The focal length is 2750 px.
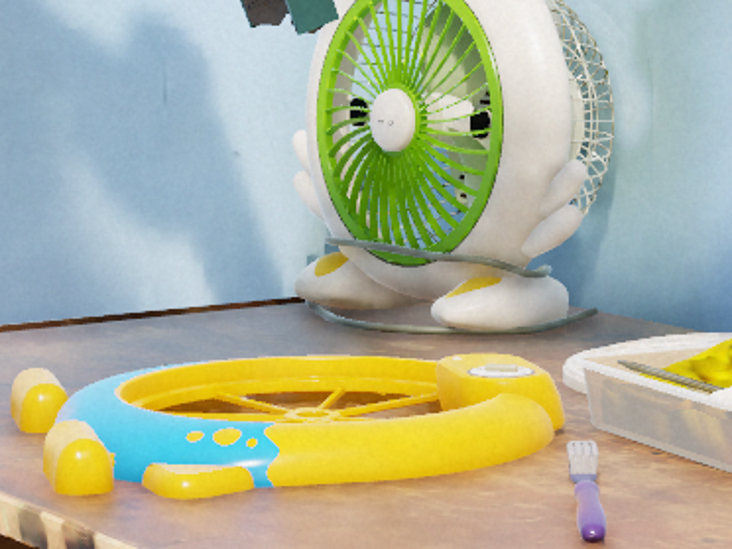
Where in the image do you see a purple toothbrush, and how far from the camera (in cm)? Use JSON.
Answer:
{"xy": [581, 473], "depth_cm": 125.5}

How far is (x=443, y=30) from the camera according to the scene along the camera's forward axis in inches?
67.59

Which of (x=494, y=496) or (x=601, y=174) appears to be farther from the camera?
(x=601, y=174)

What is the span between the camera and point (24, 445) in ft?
4.49

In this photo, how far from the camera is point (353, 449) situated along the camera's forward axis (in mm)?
1270

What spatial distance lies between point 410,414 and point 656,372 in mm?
145

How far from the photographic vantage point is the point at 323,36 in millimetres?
1821

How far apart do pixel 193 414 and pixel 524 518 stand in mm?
260

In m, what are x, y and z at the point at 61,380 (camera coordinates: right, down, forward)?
(-0.172, 0.060, 1.558)

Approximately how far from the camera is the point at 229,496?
1241 mm

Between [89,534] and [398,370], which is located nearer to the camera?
[89,534]

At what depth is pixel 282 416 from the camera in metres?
1.39

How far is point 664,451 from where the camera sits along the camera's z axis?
133.2 centimetres

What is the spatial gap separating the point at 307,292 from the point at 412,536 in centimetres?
65.6

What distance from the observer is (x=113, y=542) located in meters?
1.16

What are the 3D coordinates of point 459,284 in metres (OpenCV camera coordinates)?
(0.059, 0.006, 1.730)

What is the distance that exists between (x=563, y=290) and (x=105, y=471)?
56.8cm
